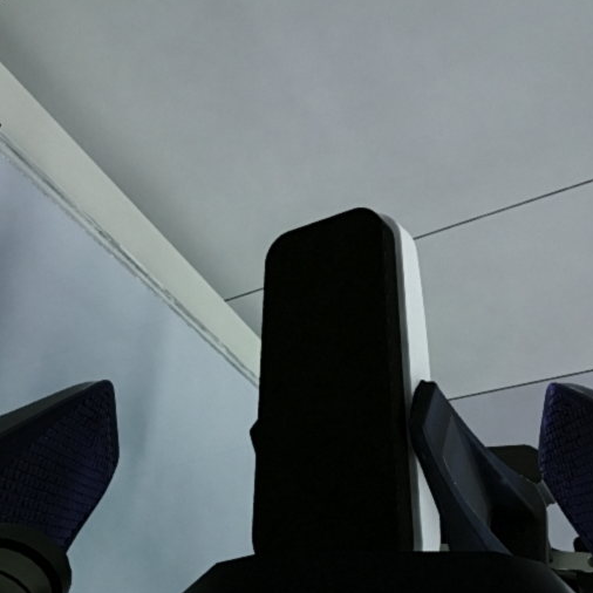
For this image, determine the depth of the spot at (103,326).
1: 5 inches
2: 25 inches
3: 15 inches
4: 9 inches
3
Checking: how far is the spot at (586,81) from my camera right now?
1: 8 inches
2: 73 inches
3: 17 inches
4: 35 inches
3
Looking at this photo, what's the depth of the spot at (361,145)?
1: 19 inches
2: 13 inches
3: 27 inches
1
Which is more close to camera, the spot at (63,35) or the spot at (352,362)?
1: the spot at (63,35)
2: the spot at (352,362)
2
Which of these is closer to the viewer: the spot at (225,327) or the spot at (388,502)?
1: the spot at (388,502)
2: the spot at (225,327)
1
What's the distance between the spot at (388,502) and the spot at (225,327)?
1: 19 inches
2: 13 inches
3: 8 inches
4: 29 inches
1
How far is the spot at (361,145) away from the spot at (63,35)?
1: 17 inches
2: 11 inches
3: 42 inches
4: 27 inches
2
